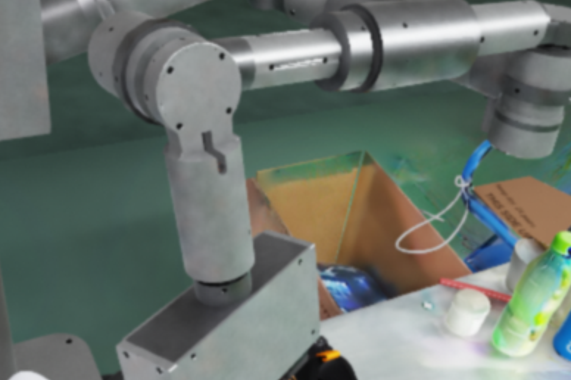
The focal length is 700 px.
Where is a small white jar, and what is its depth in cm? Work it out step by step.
Location: (468, 301)
Edge pixels: (457, 332), (477, 291)
Span in the image = √((477 − 457)² + (332 − 291)²) = 46 px
Actual span ≈ 6.6 cm
Distance = focal length × actual span / span in the image = 700 × 6.6 / 46 = 100.4 cm
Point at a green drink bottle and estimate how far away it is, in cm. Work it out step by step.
Location: (530, 307)
Edge pixels: (513, 294), (550, 315)
Span in the image = √((550 − 513)² + (315 − 294)²) = 43 px
Actual span ≈ 5.5 cm
Distance = focal length × actual span / span in the image = 700 × 5.5 / 43 = 89.5 cm
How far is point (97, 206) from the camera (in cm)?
227.2
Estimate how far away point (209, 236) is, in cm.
39.9
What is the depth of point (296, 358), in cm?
50.3
